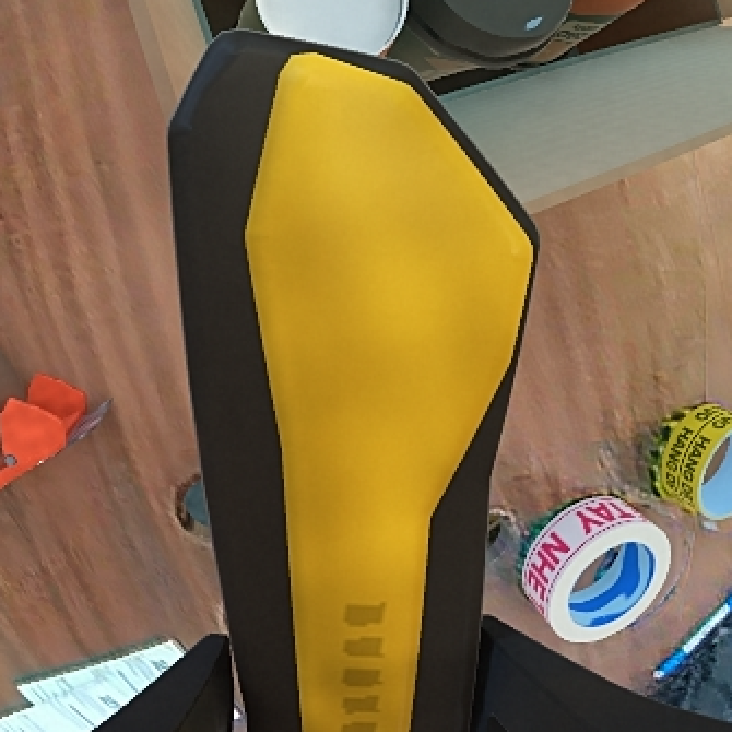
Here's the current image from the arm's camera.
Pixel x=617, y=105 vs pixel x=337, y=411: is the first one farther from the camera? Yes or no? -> yes
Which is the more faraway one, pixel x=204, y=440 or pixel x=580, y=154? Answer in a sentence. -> I'd go with pixel x=580, y=154.
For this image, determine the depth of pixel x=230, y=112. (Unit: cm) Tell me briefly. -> 4.9 centimetres.
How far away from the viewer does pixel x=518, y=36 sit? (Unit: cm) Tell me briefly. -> Approximately 20.6 centimetres.
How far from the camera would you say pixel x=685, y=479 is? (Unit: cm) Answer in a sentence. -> I'd say 43.5 centimetres.
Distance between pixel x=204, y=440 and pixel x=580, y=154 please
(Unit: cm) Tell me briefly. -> approx 11.6 centimetres
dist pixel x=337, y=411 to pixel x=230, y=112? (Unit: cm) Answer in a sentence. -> The distance is about 2.8 centimetres.
